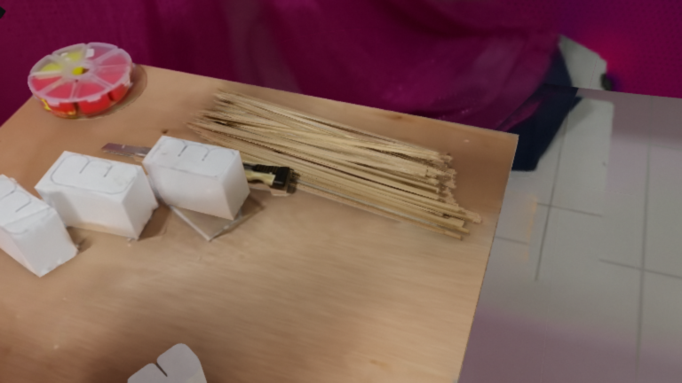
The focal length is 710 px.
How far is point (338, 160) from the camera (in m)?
0.674
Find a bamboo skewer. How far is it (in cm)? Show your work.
Pixel: (315, 136)
Endpoints: (190, 114), (439, 158)
Span in pixels = √((439 - 190)² + (158 - 114)²) = 253 px
True span ≈ 25.7 cm
Depth = focal length · true span / span in pixels = 710 · 25.7 / 253 = 72.1 cm
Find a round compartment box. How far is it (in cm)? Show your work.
Pixel: (76, 76)
Endpoints: (31, 92), (133, 66)
Span in pixels = √((133 - 31)² + (92 - 66)²) = 105 px
True span ≈ 10.6 cm
Depth = focal length · true span / span in pixels = 710 · 10.6 / 105 = 71.7 cm
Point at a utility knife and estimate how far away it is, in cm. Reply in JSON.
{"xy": [273, 182], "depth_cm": 64.7}
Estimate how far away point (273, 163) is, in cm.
67.8
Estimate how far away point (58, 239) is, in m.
0.592
